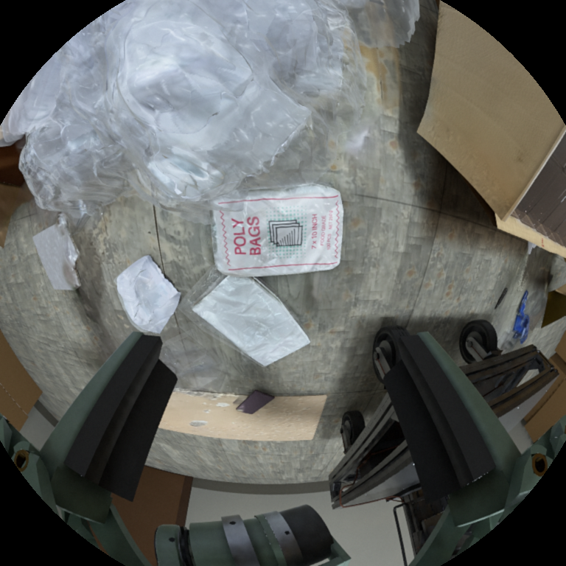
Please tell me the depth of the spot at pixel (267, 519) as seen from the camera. About 10.6 centimeters.
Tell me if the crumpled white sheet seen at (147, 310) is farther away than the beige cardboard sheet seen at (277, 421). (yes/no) No.
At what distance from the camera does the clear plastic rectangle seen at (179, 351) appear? About 52.3 centimeters.
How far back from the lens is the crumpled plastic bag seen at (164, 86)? About 10.8 centimeters.
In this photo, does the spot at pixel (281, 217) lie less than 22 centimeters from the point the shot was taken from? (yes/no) No.
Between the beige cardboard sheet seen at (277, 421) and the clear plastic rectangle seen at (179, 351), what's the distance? About 47.1 centimeters.
